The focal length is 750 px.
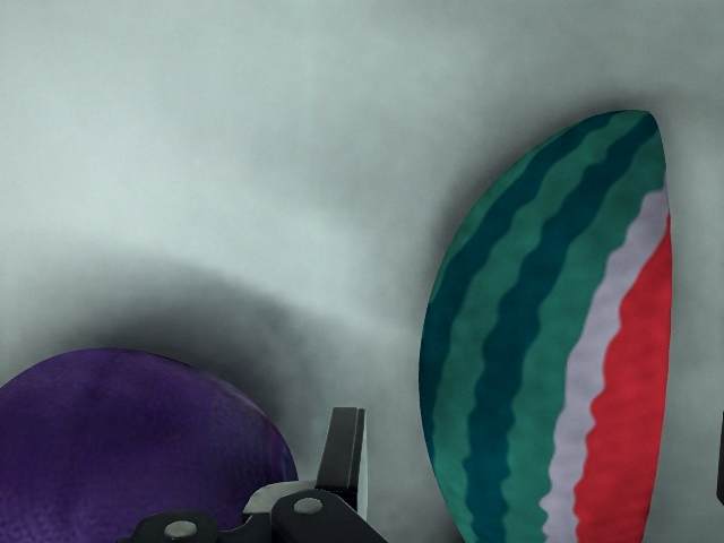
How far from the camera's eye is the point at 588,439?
0.506 ft

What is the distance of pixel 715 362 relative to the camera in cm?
19.5

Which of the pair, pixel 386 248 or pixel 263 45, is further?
pixel 386 248

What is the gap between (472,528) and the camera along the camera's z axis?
0.178 m

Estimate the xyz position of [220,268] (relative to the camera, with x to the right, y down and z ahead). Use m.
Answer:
(-0.035, -0.001, 0.185)

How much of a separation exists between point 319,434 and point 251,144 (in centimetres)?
8.5

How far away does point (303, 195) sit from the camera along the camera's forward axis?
0.575 ft

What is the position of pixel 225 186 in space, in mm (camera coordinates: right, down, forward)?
(-32, -20, 175)

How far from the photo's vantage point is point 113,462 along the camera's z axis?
15.5 cm

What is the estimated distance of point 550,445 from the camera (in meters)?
0.156

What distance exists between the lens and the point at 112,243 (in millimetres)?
183

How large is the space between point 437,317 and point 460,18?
0.062m

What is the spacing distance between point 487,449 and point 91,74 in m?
0.118

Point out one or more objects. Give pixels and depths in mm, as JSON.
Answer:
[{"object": "toy watermelon slice", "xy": [526, 259], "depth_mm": 147}]

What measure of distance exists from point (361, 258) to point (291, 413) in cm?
5.2

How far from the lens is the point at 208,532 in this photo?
109mm

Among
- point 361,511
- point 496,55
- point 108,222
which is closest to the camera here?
point 361,511

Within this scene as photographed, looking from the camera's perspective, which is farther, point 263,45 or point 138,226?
point 138,226
